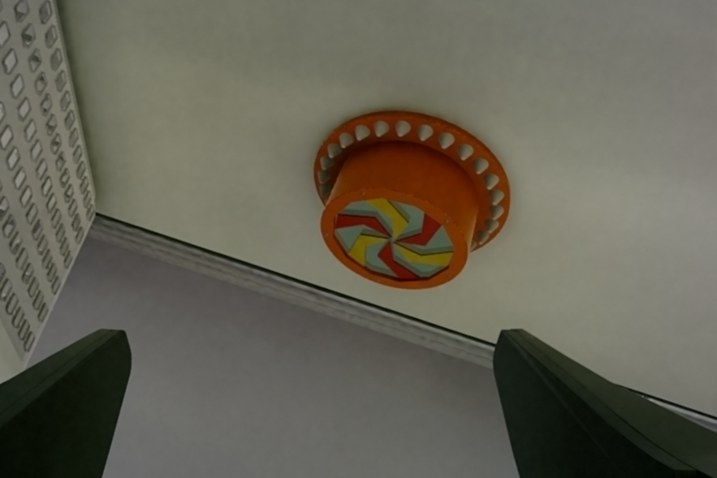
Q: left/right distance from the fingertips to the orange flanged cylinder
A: 3.1 cm to the right
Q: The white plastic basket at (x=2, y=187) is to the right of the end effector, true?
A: no
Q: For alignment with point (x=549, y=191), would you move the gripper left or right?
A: right
